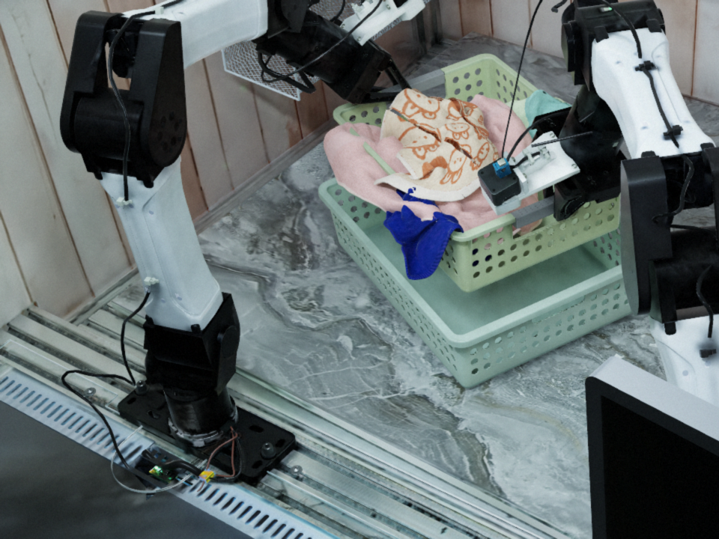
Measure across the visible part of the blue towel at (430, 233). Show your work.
Actual size ≈ 6.4 cm
Opposite edges: (401, 246), (458, 221)
Apparent size = √((458 − 401)² + (246 − 221)²) = 62 px
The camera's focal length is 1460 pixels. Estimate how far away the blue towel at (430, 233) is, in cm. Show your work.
Distance = focal length × actual size / apparent size = 1460 × 6.4 / 62 = 150.7 cm
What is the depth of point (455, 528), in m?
1.41
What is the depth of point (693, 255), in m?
1.11
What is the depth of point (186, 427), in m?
1.49
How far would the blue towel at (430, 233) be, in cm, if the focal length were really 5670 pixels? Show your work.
Distance = focal length × actual size / apparent size = 5670 × 6.4 / 62 = 585.3 cm
